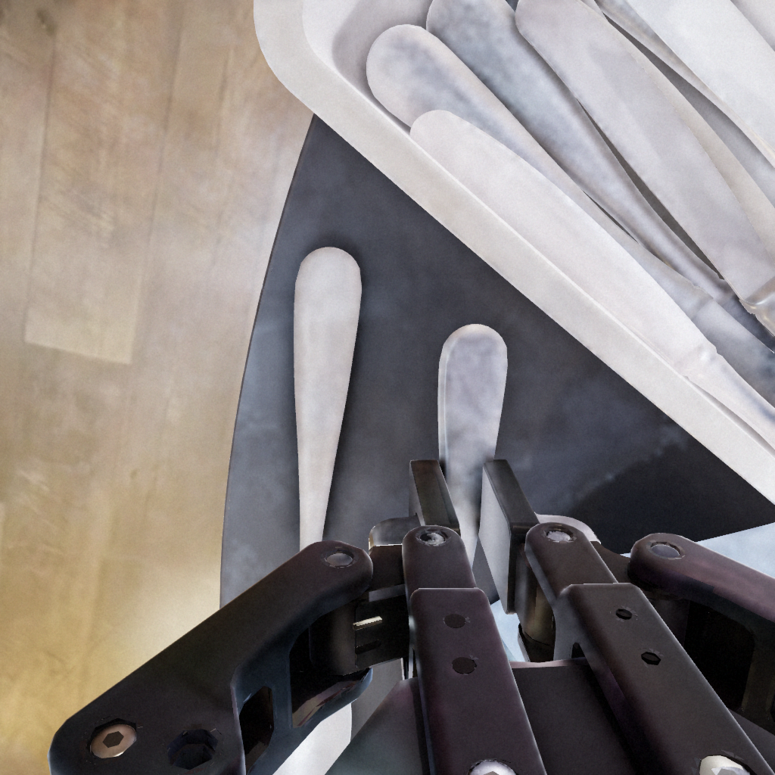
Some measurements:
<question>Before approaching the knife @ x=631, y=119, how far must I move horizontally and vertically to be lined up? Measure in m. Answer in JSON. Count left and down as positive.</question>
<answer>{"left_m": -0.047, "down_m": -0.094}</answer>
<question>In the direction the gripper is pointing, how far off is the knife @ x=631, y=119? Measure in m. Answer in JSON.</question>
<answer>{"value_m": 0.025}</answer>
